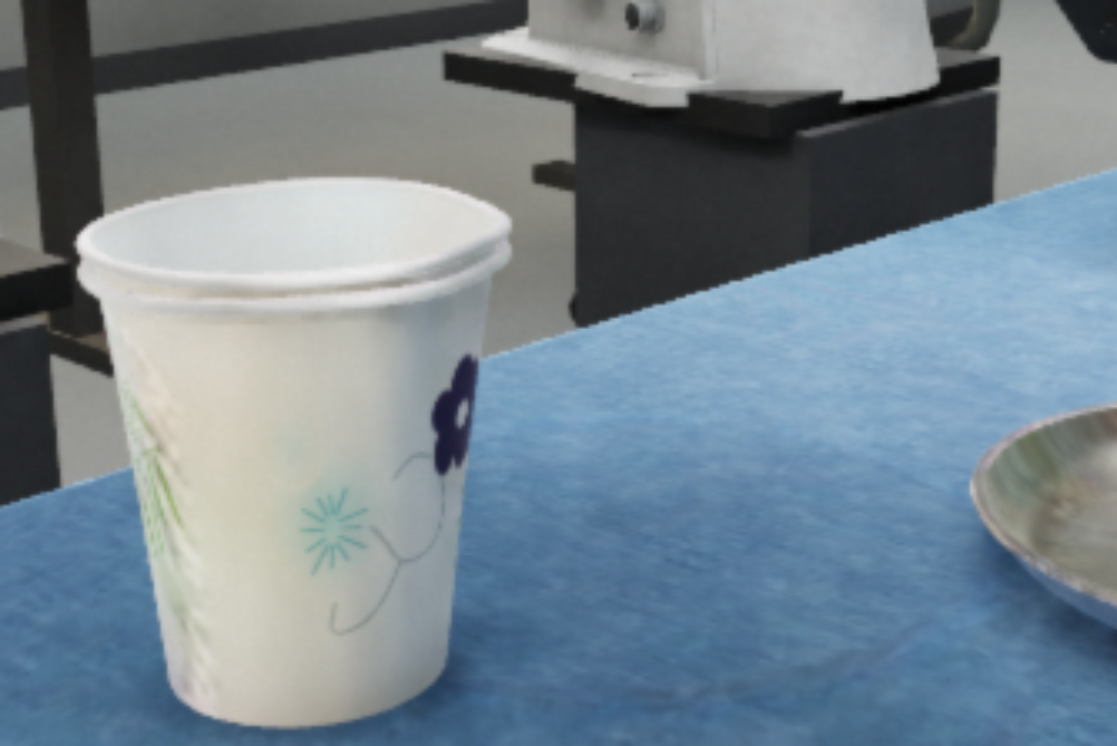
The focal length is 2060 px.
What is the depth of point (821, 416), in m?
0.521
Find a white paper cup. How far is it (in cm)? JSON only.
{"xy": [292, 399], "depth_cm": 34.0}
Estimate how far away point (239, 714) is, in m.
0.364
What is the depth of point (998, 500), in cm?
44.2
